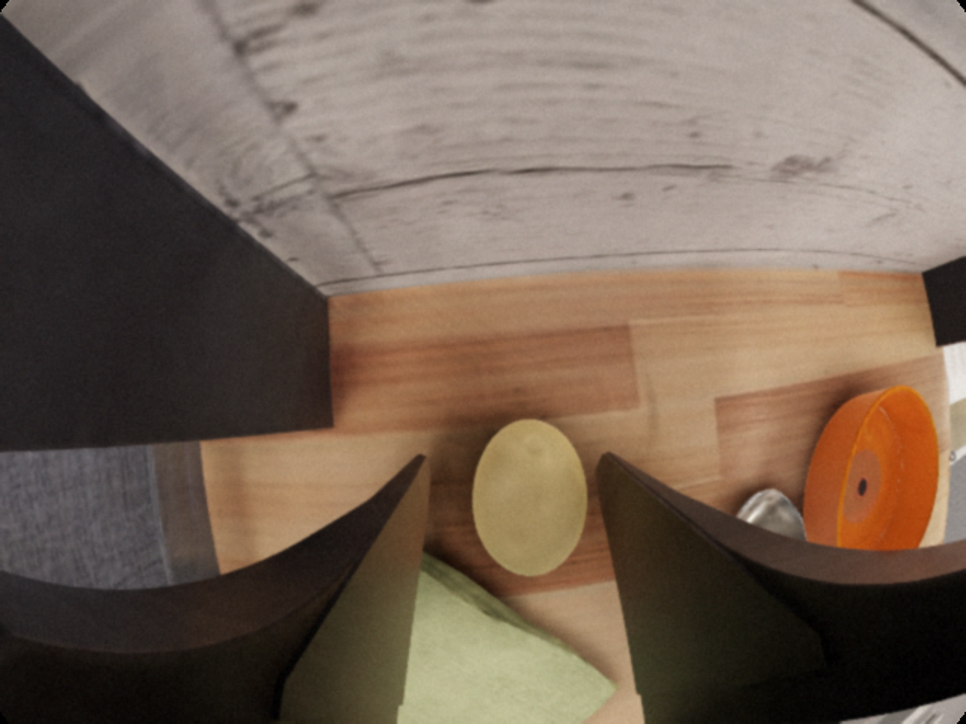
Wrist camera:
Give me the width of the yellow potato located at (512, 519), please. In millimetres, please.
32mm.

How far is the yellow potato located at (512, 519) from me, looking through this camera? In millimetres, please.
100mm.

